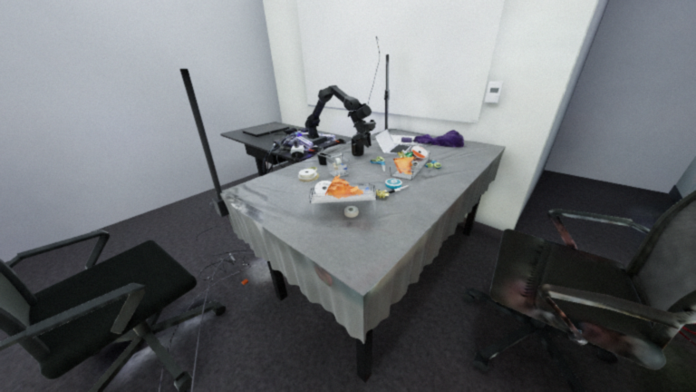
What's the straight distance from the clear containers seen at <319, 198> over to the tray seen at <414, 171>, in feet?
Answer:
About 1.8 feet.
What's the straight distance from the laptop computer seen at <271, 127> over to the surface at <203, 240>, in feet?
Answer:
About 3.8 feet.
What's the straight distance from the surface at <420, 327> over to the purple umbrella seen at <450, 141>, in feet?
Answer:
About 3.8 feet.
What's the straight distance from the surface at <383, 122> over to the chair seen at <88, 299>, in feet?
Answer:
About 7.0 feet.
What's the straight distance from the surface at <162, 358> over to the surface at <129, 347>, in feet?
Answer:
About 0.6 feet.
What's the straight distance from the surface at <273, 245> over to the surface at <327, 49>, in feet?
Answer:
About 6.9 feet.
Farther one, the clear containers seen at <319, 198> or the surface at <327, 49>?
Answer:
The surface at <327, 49>.
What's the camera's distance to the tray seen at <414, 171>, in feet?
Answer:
About 3.9 feet.
